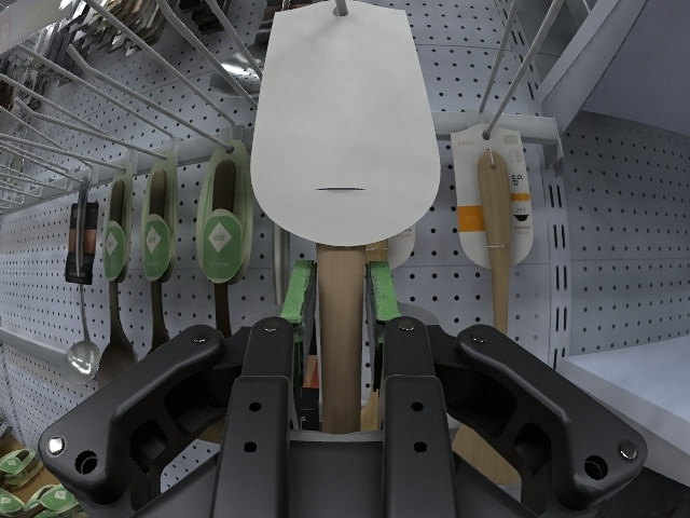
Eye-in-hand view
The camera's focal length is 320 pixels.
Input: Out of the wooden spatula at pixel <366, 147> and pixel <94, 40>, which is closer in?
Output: The wooden spatula at pixel <366, 147>, by the look of it.
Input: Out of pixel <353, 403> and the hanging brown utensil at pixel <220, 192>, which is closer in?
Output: Pixel <353, 403>, by the look of it.
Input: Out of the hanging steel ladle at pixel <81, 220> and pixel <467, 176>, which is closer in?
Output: Pixel <467, 176>, by the look of it.
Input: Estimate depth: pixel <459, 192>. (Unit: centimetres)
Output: It's roughly 29.5 centimetres from the lens.
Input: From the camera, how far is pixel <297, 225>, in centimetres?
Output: Around 11.4 centimetres.
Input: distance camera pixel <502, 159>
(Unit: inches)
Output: It's about 10.8 inches away.
